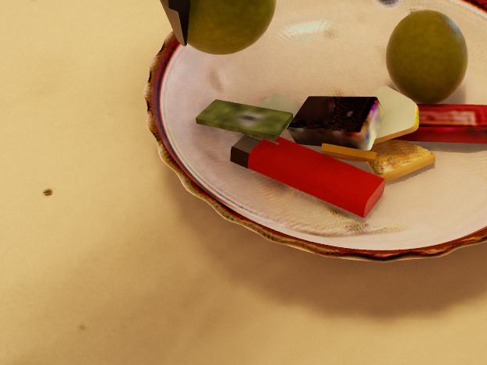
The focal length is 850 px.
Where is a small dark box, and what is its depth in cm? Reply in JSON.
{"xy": [359, 124], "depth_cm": 44.1}
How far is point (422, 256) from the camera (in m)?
0.380
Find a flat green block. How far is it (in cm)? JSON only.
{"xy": [225, 120], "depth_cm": 47.5}
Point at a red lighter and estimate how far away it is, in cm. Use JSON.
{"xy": [364, 186], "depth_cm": 42.9}
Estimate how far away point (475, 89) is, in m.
0.491
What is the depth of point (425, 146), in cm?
46.8
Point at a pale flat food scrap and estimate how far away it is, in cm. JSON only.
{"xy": [401, 105], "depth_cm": 45.4}
